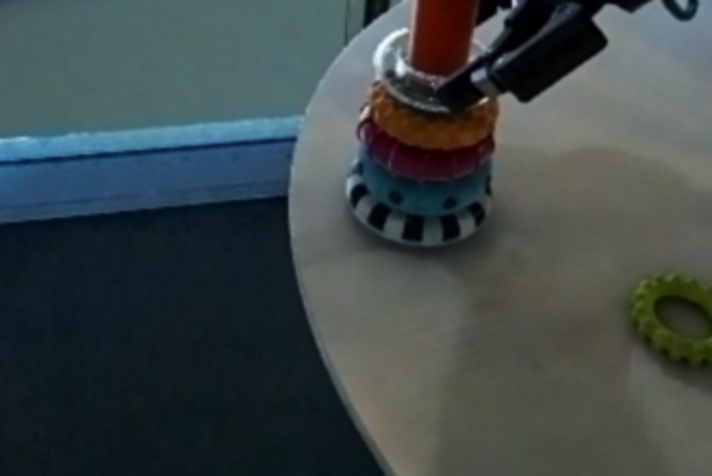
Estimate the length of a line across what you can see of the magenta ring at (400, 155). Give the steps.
Actual size ≈ 8.7 cm
Edges: (358, 135), (485, 159)
Apparent size = sqrt((485 - 358)^2 + (159 - 135)^2) = 129 px
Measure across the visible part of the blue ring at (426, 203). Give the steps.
Actual size ≈ 9.0 cm
Edges: (358, 175), (488, 188)
Apparent size = sqrt((488 - 358)^2 + (188 - 175)^2) = 131 px
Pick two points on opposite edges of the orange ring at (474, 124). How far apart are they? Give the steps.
Actual size ≈ 8.2 cm
Edges: (369, 108), (492, 128)
Apparent size = sqrt((492 - 369)^2 + (128 - 108)^2) = 125 px
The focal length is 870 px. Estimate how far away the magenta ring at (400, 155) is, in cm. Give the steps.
Depth = focal length * actual size / apparent size = 870 * 8.7 / 129 = 58.7 cm
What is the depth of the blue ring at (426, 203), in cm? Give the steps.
Depth = focal length * actual size / apparent size = 870 * 9.0 / 131 = 59.8 cm
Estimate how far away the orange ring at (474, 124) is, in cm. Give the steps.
Depth = focal length * actual size / apparent size = 870 * 8.2 / 125 = 57.1 cm
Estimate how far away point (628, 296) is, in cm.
58.4
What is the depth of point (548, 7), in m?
0.500
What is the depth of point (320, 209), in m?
0.629
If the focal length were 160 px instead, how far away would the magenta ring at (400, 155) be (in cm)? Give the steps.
Depth = focal length * actual size / apparent size = 160 * 8.7 / 129 = 10.8 cm
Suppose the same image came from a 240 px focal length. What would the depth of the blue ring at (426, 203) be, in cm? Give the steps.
Depth = focal length * actual size / apparent size = 240 * 9.0 / 131 = 16.5 cm
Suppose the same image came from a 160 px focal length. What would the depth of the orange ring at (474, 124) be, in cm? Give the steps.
Depth = focal length * actual size / apparent size = 160 * 8.2 / 125 = 10.5 cm
